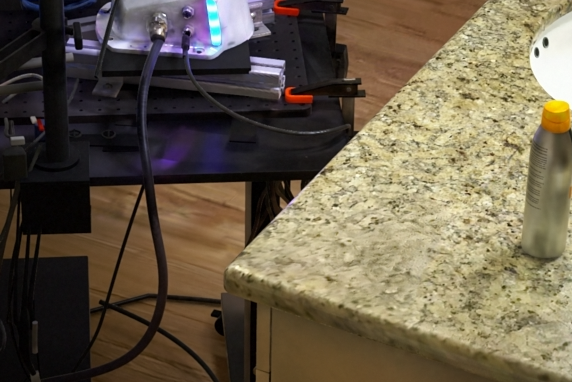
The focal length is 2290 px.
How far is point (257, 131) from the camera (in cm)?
310.8
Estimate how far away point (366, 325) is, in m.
2.568
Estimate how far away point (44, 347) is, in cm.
362.1
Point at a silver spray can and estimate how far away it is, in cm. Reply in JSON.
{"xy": [545, 205], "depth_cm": 262.5}
